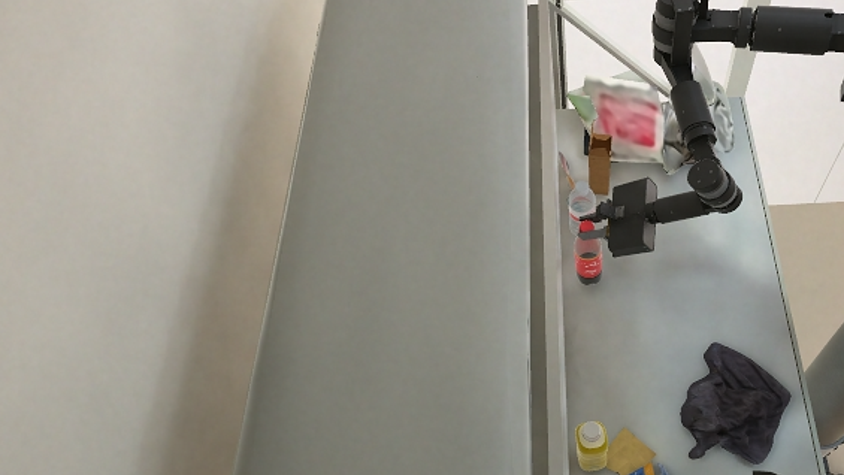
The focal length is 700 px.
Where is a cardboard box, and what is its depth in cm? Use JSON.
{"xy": [599, 150], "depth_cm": 157.0}
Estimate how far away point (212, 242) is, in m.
1.287
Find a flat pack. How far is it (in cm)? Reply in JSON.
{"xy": [619, 111], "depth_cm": 175.3}
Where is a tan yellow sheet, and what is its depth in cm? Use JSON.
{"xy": [622, 448], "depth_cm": 139.5}
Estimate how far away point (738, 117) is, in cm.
176.2
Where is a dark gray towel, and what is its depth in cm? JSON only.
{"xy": [741, 399], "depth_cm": 138.3}
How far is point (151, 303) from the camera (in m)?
1.093
